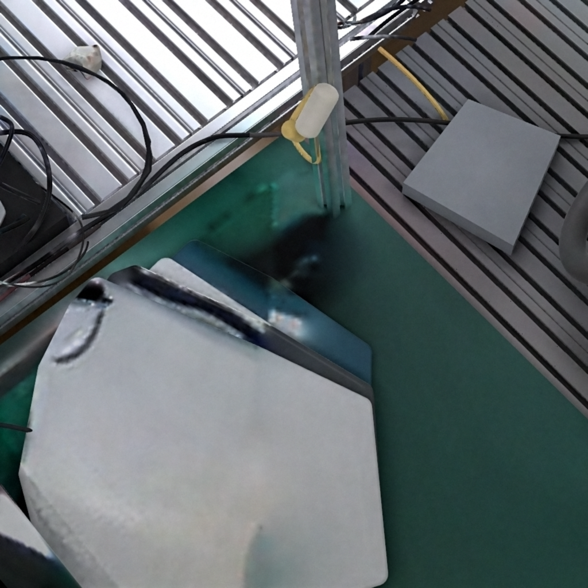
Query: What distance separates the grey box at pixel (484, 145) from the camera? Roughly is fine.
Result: roughly 5 feet
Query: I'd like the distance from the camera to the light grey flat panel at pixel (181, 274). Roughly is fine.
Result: roughly 5 feet
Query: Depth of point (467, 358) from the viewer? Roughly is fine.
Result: roughly 5 feet
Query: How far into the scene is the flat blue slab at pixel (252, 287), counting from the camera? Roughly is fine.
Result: roughly 5 feet
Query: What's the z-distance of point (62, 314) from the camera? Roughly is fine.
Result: roughly 5 feet
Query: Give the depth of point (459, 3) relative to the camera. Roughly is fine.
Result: roughly 9 feet
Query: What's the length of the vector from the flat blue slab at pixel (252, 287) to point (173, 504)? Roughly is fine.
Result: roughly 1 foot
